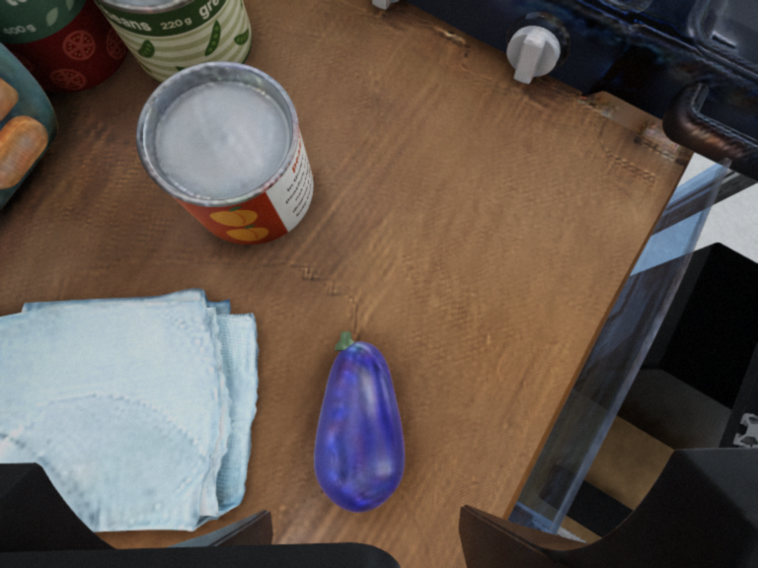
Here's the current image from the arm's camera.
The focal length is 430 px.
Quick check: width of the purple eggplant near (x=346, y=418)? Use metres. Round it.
I'd say 0.04 m.
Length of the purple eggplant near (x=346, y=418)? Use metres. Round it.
Maybe 0.07 m.
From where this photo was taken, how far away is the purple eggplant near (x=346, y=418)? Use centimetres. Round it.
18 cm from the camera.
